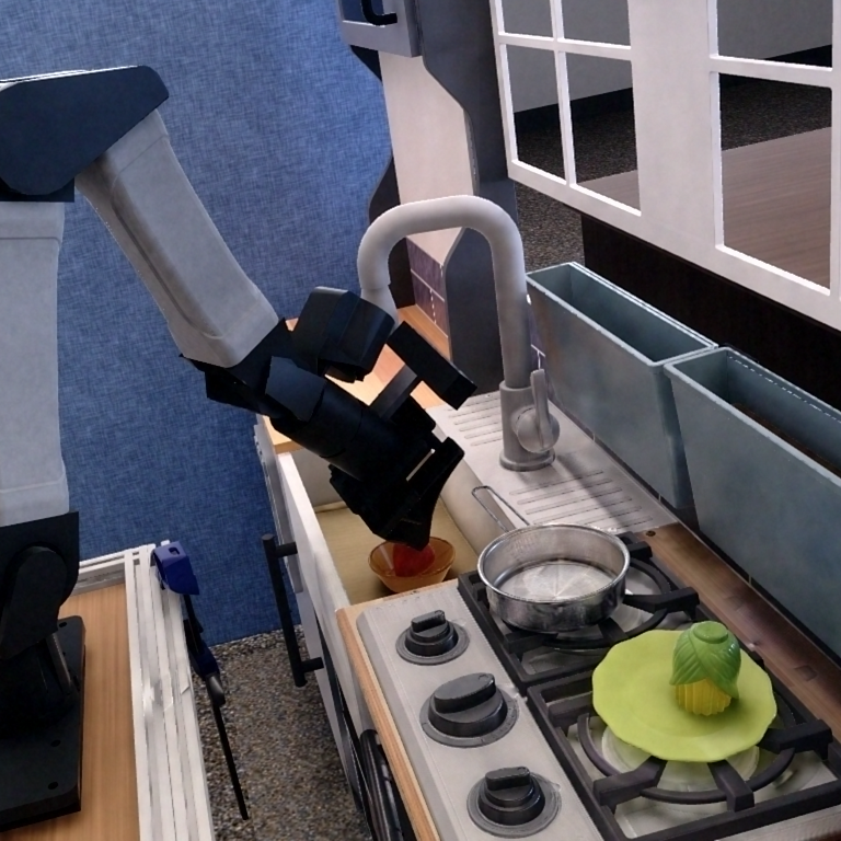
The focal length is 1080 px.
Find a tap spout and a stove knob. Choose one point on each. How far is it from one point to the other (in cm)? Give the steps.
Tap spout: at (510, 338), depth ≈ 91.9 cm
Stove knob: at (456, 699), depth ≈ 64.0 cm
Gap in the image plane ≈ 24.8 cm
Depth gap = 91.9 - 64.0 = 27.9 cm
Distance = √(gap in the image plane² + depth gap²) = √(24.8² + 27.9²) = 37.3 cm
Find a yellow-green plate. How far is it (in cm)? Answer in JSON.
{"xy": [631, 665], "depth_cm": 62.9}
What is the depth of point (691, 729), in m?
0.583
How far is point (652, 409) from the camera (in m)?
0.744
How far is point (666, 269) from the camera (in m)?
1.082
